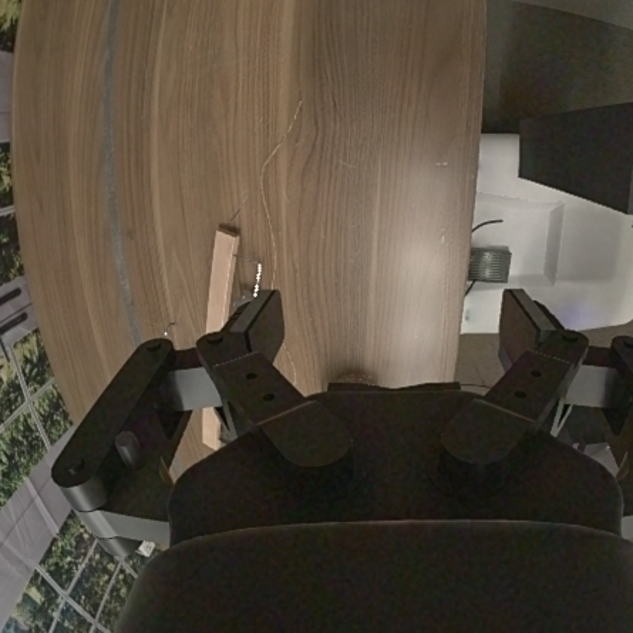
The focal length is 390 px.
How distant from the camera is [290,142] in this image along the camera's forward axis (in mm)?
395

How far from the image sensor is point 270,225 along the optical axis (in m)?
0.44

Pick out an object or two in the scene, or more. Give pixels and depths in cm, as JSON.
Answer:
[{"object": "wooden bar", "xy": [224, 266], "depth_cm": 45.3}]

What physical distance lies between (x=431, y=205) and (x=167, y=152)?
326 mm

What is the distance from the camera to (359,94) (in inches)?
14.06

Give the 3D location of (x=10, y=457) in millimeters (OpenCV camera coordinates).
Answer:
(-569, 269, 535)

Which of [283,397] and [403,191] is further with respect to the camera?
[403,191]

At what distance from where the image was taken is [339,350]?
0.49 m

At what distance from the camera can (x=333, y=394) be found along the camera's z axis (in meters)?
0.09

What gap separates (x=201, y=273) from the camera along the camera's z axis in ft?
1.60

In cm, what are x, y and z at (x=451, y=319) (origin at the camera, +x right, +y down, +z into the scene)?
(15.9, 0.5, 44.1)

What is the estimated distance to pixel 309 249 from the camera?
17.39 inches

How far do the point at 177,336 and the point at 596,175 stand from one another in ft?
2.08

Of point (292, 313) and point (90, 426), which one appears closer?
point (90, 426)

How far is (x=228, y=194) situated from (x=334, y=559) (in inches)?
17.79

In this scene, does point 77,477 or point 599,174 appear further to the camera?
point 599,174

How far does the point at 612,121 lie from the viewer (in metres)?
0.34

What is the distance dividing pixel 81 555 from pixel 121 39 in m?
0.99
